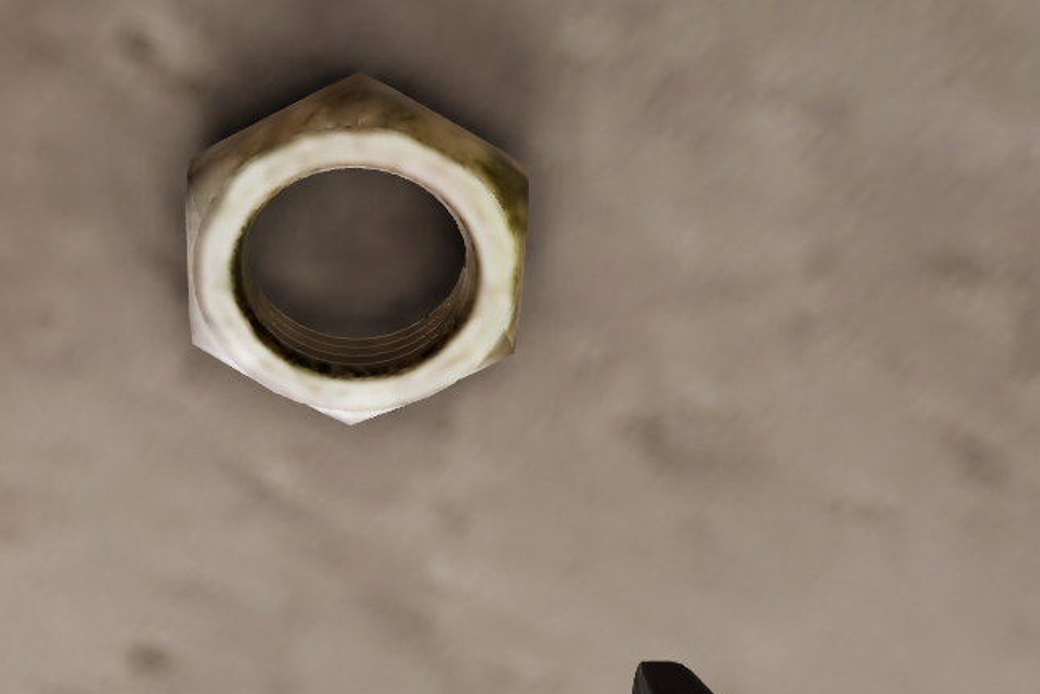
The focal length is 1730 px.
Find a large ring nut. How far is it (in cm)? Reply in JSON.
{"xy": [281, 352], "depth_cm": 18.6}
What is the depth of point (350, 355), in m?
0.190
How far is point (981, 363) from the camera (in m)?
0.192
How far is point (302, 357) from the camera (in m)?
0.187
